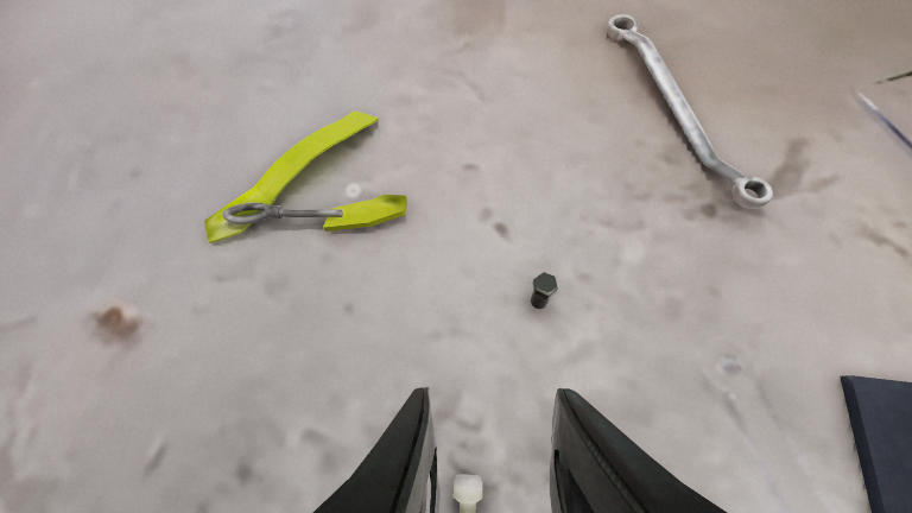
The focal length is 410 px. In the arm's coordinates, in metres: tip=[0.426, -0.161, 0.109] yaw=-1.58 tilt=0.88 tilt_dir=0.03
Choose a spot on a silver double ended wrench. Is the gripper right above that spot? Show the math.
Silver double ended wrench: pixel (700, 138)
Where the gripper would land: (483, 435)
Gap right in the image ~ 0.132 m
Gap up in the image ~ 0.159 m
Image right, in the arm's axes = (cos(yaw), sin(yaw)) = (cos(-1.58), sin(-1.58)) = (-0.009, -1.000)
Image up, in the arm's axes = (-sin(yaw), cos(yaw)) = (1.000, -0.009)
Move = gap right * image right + gap up * image up = 0.132 * (-0.009, -1.000) + 0.159 * (1.000, -0.009) = (0.158, -0.133) m
Target = tip + move = (0.426, -0.161) + (0.158, -0.133) = (0.584, -0.294) m
Length of the move = sqrt(0.158**2 + (-0.133)**2) = 0.207 m
Lined up (within 0.02 m)? 0.207 >= 0.02, so no
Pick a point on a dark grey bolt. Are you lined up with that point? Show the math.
Dark grey bolt: pixel (544, 283)
Where the gripper would land: (483, 435)
Gap right in the image ~ 0.029 m
Gap up in the image ~ 0.062 m
Image right, in the arm's axes = (cos(yaw), sin(yaw)) = (cos(-1.58), sin(-1.58)) = (-0.009, -1.000)
Image up, in the arm's axes = (-sin(yaw), cos(yaw)) = (1.000, -0.009)
Move = gap right * image right + gap up * image up = 0.029 * (-0.009, -1.000) + 0.062 * (1.000, -0.009) = (0.062, -0.030) m
Target = tip + move = (0.426, -0.161) + (0.062, -0.030) = (0.488, -0.191) m
Length of the move = sqrt(0.062**2 + (-0.030)**2) = 0.069 m
Lined up (within 0.02 m)? 0.069 >= 0.02, so no
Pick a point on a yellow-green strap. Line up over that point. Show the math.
Yellow-green strap: pixel (308, 147)
Where the gripper would land: (483, 435)
Gap right in the image ~ -0.098 m
Gap up in the image ~ 0.155 m
Image right, in the arm's axes = (cos(yaw), sin(yaw)) = (cos(-1.58), sin(-1.58)) = (-0.009, -1.000)
Image up, in the arm's axes = (-sin(yaw), cos(yaw)) = (1.000, -0.009)
Move = gap right * image right + gap up * image up = -0.098 * (-0.009, -1.000) + 0.155 * (1.000, -0.009) = (0.156, 0.097) m
Target = tip + move = (0.426, -0.161) + (0.156, 0.097) = (0.582, -0.064) m
Length of the move = sqrt(0.156**2 + 0.097**2) = 0.184 m
Lined up before the move (within 0.02 m)? 0.184 >= 0.02, so no
